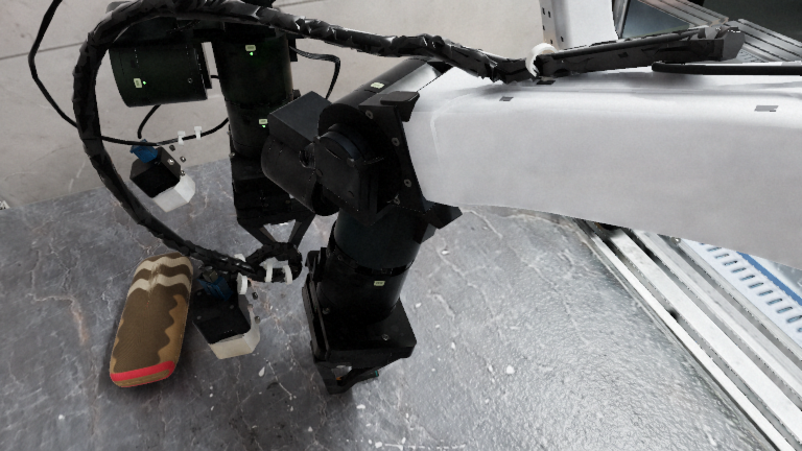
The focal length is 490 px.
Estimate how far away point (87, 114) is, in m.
0.235
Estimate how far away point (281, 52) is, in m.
0.382
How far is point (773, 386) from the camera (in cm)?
40.9
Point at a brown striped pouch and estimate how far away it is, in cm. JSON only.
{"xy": [133, 362], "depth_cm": 44.1}
